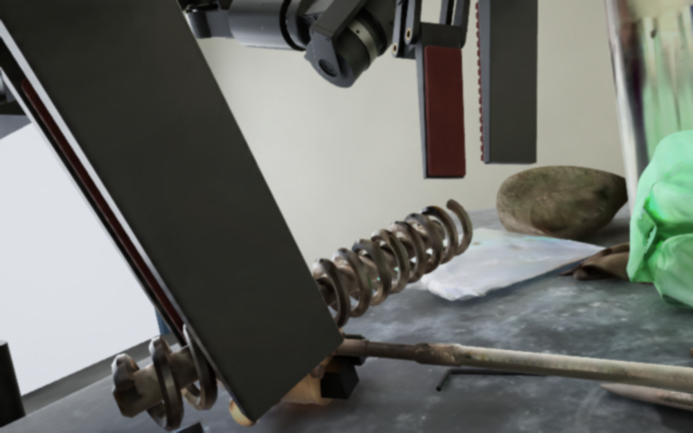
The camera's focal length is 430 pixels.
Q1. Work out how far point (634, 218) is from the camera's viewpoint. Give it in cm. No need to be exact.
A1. approximately 32 centimeters

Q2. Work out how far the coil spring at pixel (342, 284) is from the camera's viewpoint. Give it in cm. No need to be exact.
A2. approximately 10 centimeters

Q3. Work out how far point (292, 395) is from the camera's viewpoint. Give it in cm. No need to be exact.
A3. approximately 26 centimeters

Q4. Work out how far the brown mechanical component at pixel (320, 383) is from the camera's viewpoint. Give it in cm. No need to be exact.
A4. approximately 27 centimeters

